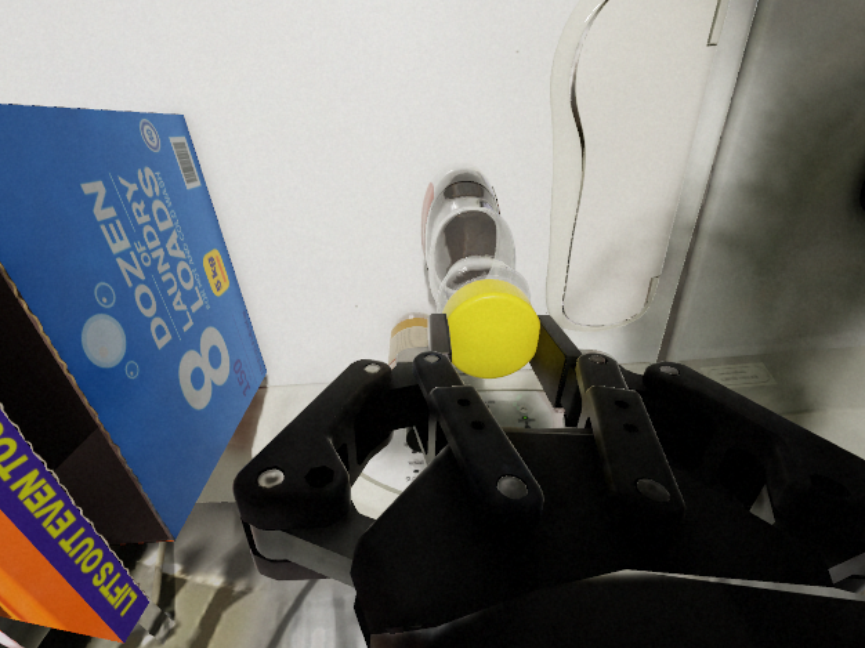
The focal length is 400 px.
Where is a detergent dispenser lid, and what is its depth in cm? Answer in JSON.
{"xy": [628, 152], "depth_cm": 36.4}
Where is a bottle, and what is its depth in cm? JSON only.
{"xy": [487, 249], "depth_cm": 20.6}
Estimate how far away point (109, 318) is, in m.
0.254
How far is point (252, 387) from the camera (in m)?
0.453
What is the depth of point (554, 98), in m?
0.353
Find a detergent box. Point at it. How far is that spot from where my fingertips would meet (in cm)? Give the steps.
Where the fingertips would meet: at (487, 333), depth ≈ 16.9 cm
Detergent box: at (13, 272), depth ≈ 19.5 cm
Ahead = object depth - fingertip depth = 19.5 - 16.9 = 2.6 cm
Right of the fingertips ≈ -22.8 cm
Down from the fingertips ≈ -3.1 cm
Total distance = √(ahead² + right² + down²) = √(2.6² + (-22.8)² + (-3.1)²) = 23.2 cm
